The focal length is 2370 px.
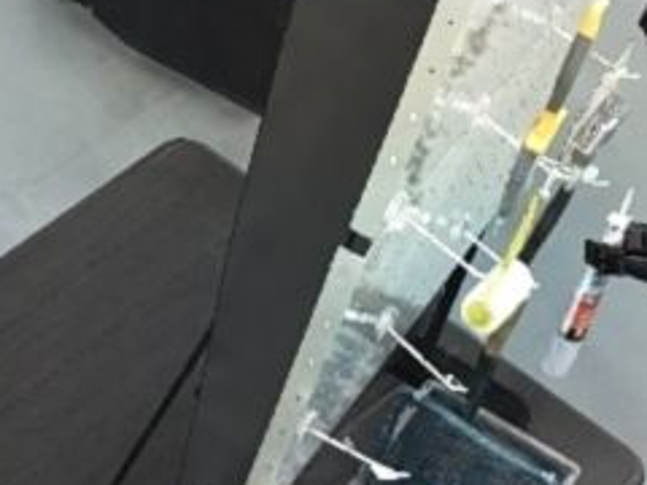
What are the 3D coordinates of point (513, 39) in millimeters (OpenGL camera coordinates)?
(168, 180, -2094)

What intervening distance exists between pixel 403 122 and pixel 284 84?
12.8cm

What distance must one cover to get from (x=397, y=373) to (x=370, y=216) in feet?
2.933

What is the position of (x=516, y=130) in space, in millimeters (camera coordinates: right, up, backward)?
(201, 117, -2464)

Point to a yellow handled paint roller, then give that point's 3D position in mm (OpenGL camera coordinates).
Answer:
(481,319), at (149, -72, -2228)

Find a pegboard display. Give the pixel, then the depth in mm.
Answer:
[424,52], 1862 mm

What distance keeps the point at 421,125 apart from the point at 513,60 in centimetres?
29.5

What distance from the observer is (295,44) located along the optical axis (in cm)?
179.9

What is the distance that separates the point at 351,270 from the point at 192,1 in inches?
88.07

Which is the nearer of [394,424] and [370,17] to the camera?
[370,17]

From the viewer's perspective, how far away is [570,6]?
92.24 inches

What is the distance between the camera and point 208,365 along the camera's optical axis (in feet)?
6.577

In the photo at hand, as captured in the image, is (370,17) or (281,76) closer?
(281,76)

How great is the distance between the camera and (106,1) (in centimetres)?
431.3

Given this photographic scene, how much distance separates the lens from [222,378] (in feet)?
6.791

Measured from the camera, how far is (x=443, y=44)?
184.9 centimetres

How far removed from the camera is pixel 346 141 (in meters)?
2.101

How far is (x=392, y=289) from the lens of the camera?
2.242 m
